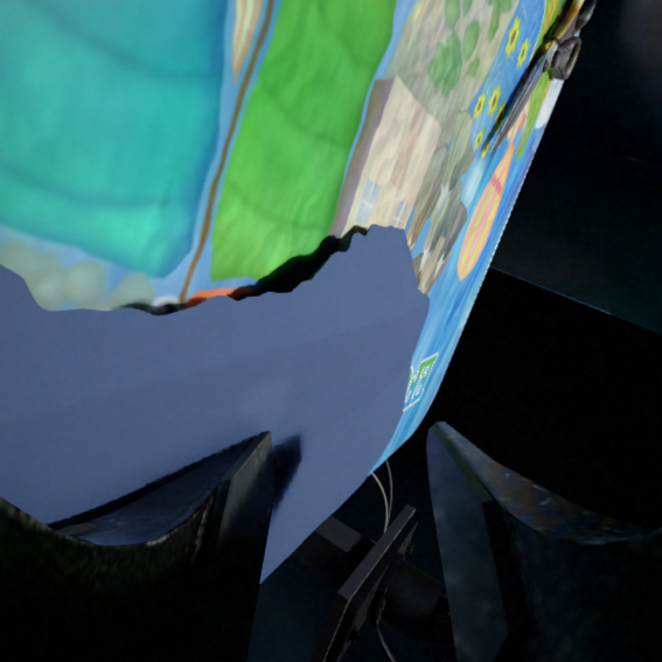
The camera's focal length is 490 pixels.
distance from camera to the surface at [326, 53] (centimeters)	12.4
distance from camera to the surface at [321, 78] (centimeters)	12.7
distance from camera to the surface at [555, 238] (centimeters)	68.5
